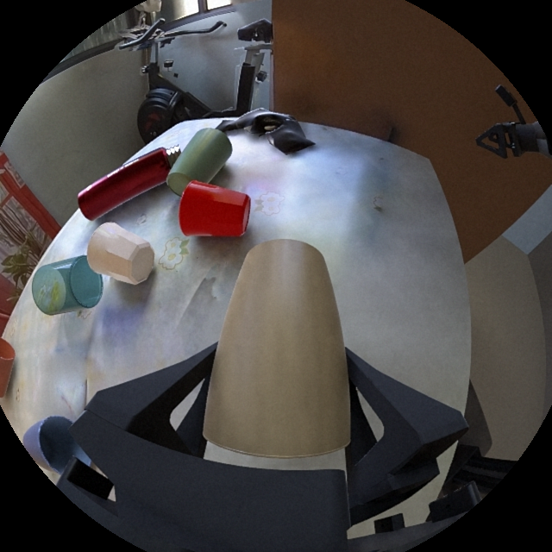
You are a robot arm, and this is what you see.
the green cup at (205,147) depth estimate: 24.4 centimeters
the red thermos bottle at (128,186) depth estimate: 25.4 centimeters
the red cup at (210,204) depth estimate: 19.2 centimeters
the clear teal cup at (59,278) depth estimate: 14.2 centimeters
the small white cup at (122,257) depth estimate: 16.9 centimeters
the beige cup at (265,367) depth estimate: 7.0 centimeters
